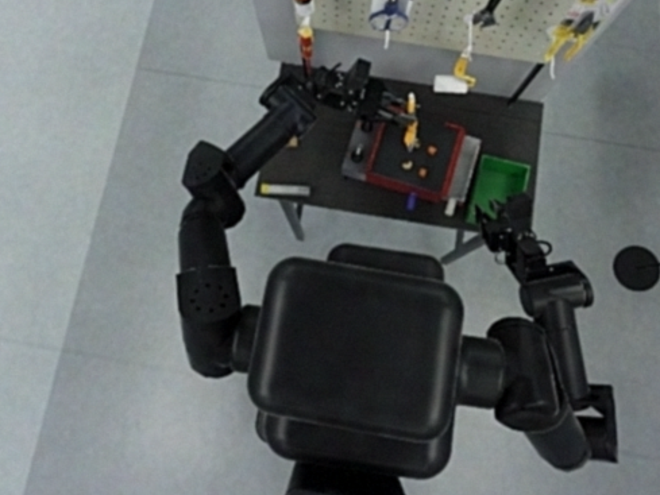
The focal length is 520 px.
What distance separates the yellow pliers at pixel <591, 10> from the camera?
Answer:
From the lens, the yellow pliers at pixel <591, 10> is about 866 millimetres away.
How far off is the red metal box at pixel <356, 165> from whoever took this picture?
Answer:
Along the camera's viewing axis, the red metal box at pixel <356, 165> is 1316 millimetres out.
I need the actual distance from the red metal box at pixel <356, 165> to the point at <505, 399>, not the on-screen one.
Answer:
A string stretched from the red metal box at pixel <356, 165> to the point at <505, 399> would measure 760 millimetres.
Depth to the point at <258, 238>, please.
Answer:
The camera is separated from the point at <258, 238> by 2270 millimetres.
